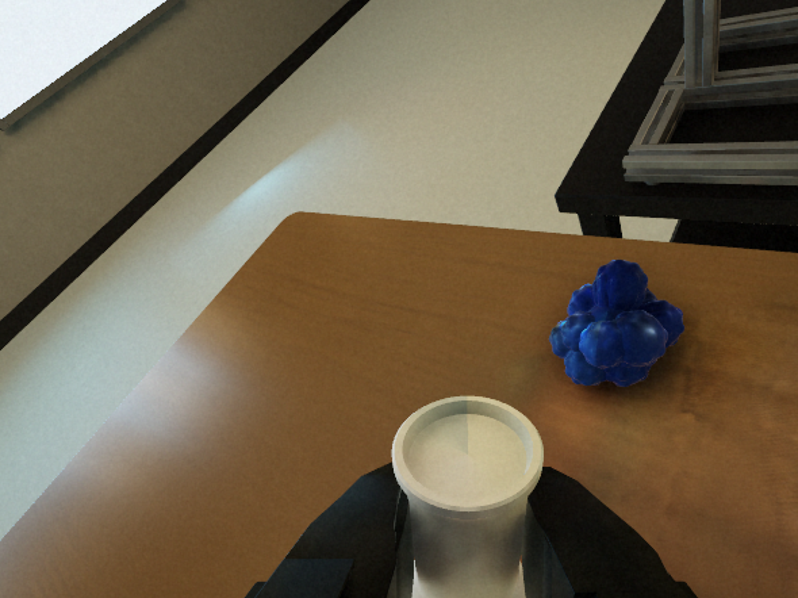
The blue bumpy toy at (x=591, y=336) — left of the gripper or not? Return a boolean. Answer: false
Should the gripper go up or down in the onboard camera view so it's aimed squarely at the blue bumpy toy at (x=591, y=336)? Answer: Pointing the TCP at the blue bumpy toy at (x=591, y=336) means moving it in the image up.
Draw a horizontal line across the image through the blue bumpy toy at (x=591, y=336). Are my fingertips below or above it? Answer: In the image, the fingertips are below the blue bumpy toy at (x=591, y=336).
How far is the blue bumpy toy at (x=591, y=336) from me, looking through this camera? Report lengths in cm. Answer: The distance from the camera to the blue bumpy toy at (x=591, y=336) is 15.3 cm.
